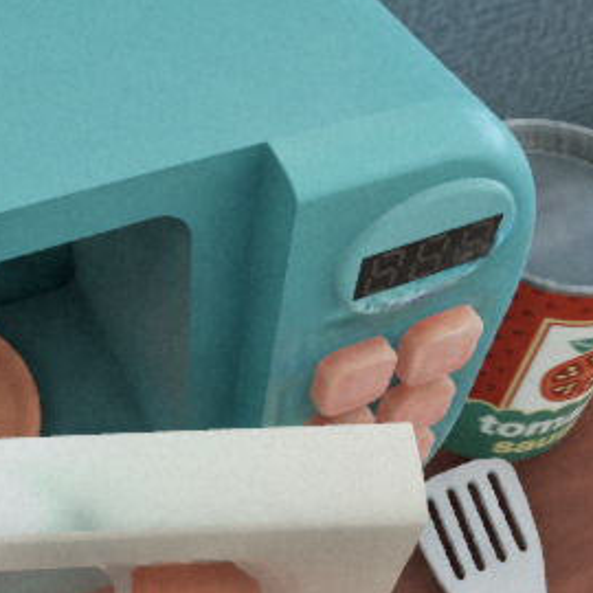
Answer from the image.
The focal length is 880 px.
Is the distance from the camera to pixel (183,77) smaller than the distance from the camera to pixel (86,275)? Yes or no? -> yes
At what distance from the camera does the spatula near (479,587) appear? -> 25.2 cm, roughly.
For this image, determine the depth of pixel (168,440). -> 10.5 cm, roughly.
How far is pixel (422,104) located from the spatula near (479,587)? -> approx 15.3 cm
